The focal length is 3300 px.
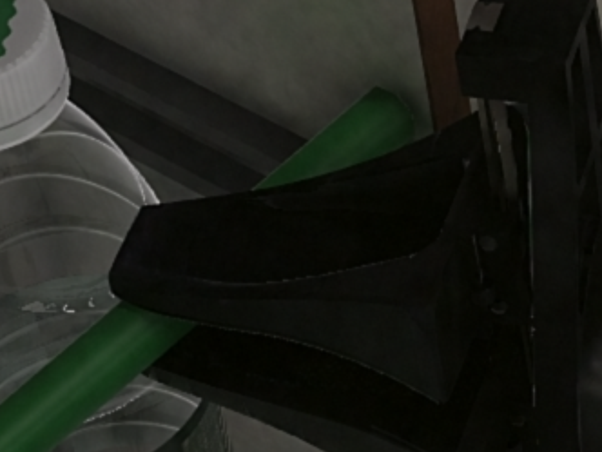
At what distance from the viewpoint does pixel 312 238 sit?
592mm

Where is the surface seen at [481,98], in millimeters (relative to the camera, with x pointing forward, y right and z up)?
(545, 30, 21)

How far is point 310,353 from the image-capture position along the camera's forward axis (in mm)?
601

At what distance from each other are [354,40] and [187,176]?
0.076m

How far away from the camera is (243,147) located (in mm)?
669

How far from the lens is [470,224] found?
1.840 ft

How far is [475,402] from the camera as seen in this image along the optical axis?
58.6cm

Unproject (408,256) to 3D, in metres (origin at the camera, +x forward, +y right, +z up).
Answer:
(0.562, 0.018, -0.005)

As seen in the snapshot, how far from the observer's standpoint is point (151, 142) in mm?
700

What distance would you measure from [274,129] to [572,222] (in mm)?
140

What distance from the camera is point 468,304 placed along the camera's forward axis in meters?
0.568

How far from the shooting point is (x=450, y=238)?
0.559 m

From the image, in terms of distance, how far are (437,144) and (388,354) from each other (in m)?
0.042
